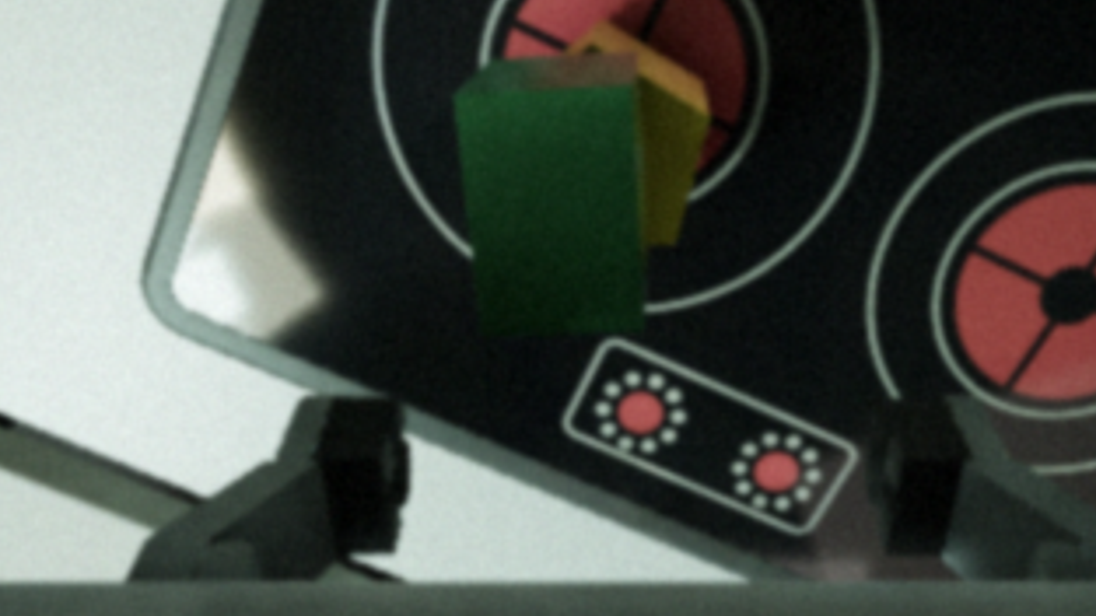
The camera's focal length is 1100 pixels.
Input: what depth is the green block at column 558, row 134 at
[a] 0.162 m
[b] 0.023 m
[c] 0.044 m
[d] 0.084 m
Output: a
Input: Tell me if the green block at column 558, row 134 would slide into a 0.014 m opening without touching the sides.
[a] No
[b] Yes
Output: a
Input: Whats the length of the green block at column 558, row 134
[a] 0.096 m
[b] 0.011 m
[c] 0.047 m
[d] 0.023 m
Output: c
